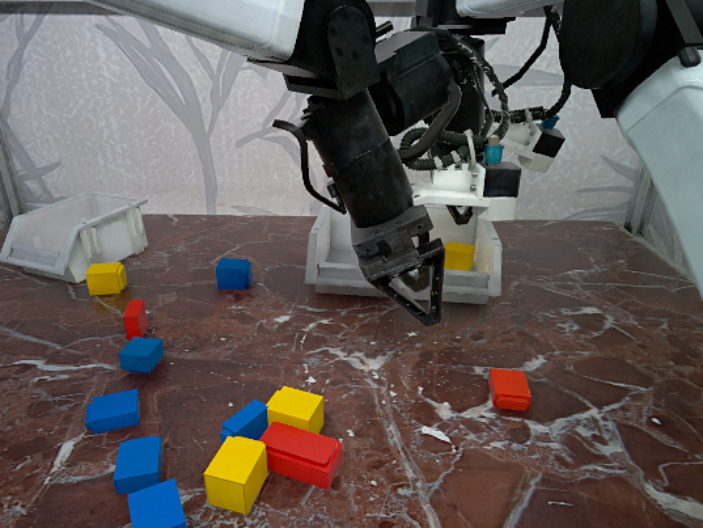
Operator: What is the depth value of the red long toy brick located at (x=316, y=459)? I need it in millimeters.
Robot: Approximately 378 mm.
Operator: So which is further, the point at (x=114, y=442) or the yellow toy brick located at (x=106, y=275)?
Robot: The yellow toy brick located at (x=106, y=275).
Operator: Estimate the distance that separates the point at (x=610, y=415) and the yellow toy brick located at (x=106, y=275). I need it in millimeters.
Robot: Approximately 597 mm.
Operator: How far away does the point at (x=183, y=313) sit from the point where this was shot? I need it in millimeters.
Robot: Approximately 610 mm.
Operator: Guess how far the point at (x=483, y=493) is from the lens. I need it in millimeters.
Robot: Approximately 384 mm.
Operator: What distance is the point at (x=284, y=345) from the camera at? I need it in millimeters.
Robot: Approximately 554 mm.
